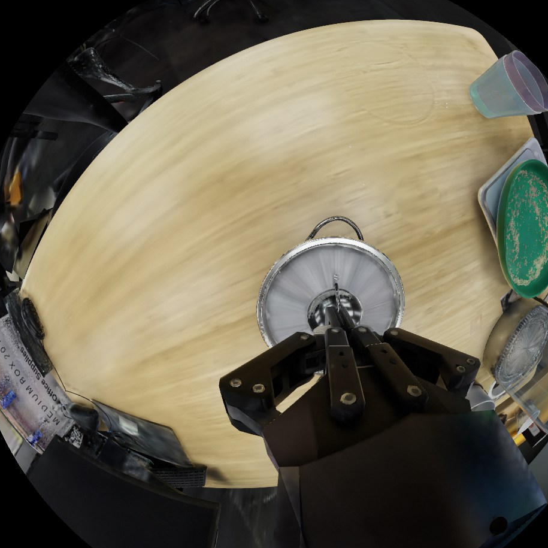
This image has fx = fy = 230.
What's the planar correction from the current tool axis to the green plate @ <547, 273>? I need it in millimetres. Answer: right by 350 mm, up by 40 mm
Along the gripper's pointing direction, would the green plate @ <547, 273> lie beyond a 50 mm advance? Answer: no
